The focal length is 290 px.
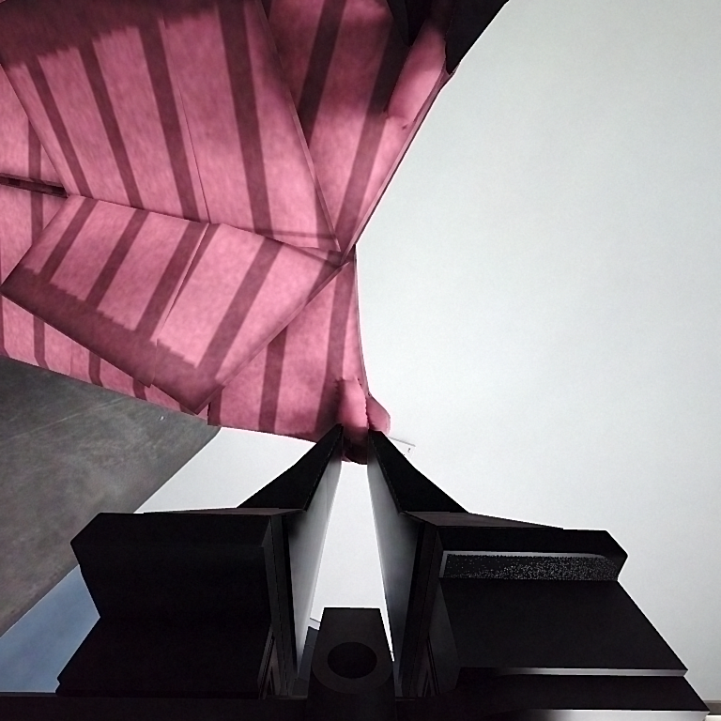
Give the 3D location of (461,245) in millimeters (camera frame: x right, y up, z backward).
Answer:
(189, 215, -539)

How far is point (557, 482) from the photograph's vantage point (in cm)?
69.2

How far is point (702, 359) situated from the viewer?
20.62 inches

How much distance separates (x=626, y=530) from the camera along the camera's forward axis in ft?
2.304

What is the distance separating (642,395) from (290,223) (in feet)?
2.475

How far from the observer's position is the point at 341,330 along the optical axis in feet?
0.422

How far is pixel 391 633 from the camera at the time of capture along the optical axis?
0.077 m

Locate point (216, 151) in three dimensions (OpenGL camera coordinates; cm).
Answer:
(-5.1, 7.4, -10.3)

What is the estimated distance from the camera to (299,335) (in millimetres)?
128

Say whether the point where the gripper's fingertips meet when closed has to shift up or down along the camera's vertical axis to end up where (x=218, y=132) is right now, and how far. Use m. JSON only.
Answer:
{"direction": "up", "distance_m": 0.111}

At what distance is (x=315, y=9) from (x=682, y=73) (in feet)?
1.988

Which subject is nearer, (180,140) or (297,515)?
(297,515)

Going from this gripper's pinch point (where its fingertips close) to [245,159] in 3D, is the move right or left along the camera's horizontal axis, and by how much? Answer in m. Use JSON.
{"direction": "left", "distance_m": 0.039}

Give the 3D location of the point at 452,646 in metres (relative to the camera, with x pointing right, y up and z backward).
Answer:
(0.012, -0.038, -0.039)

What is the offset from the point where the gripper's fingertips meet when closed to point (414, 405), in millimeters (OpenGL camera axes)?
(133, -75, -571)

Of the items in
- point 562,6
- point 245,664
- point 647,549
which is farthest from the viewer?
point 647,549

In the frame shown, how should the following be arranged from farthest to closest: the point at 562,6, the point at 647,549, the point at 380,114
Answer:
the point at 647,549 > the point at 562,6 > the point at 380,114

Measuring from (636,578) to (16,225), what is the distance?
1.251 m

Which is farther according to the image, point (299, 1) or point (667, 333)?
point (667, 333)

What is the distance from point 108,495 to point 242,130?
0.680 meters

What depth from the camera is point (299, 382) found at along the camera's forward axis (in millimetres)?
131

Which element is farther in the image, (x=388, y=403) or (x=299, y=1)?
(x=388, y=403)

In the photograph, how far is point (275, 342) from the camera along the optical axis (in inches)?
5.09

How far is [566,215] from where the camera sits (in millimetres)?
486

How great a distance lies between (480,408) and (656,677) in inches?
26.46

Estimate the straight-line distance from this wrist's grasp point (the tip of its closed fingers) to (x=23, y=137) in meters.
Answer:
0.197

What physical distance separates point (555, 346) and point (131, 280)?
0.661m
